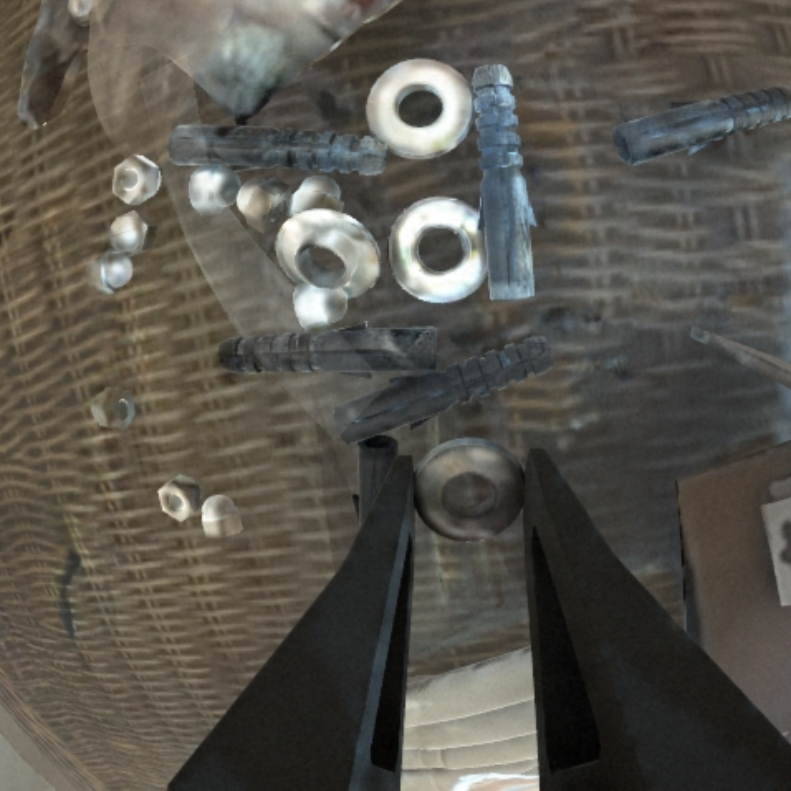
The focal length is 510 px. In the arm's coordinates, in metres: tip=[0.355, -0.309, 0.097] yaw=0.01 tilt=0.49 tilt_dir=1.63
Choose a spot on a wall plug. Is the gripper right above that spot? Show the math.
Wall plug: at (498, 182)
Spot straight below the gripper: (467, 429)
Error right in the image ≈ 0.006 m
Error up in the image ≈ 0.059 m
Image right, in the arm's axes = (cos(yaw), sin(yaw)) = (cos(0.01), sin(0.01)) = (1.000, 0.010)
Image up, in the arm's axes = (-sin(yaw), cos(yaw)) = (-0.010, 1.000)
Move = error right · image right + error up · image up = 0.006 · (1.000, 0.010) + 0.059 · (-0.010, 1.000) = (0.005, 0.059) m
New position = tip + move = (0.355, -0.309) + (0.005, 0.059) = (0.360, -0.250) m
Distance to move = √(0.005² + 0.059²) = 0.059 m
Lined up (within 0.02 m)? 0.059 ≥ 0.02, so no
